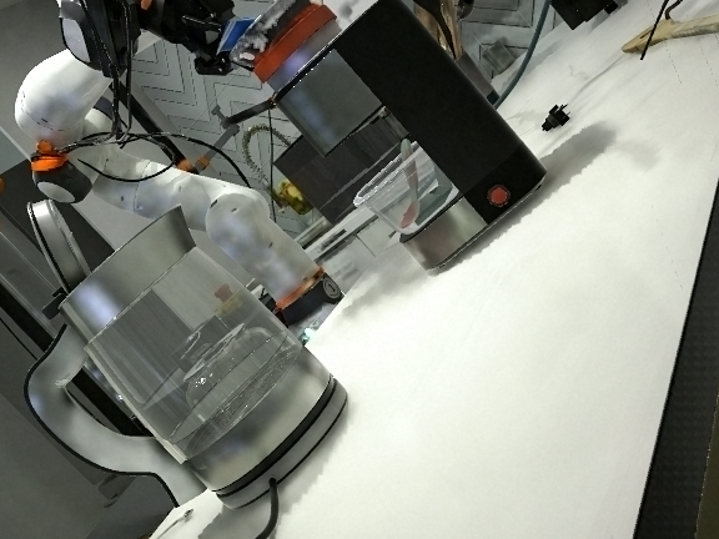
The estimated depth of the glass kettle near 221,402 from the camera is 63.3 centimetres.
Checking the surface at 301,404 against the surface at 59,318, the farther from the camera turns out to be the surface at 59,318.
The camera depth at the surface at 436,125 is 79.4 centimetres.
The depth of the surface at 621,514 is 30.2 centimetres.
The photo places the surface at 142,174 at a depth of 146.9 centimetres.
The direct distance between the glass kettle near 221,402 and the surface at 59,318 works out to 213.0 centimetres.
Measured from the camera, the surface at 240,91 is 281.9 centimetres away.
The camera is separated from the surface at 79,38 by 104.6 centimetres.
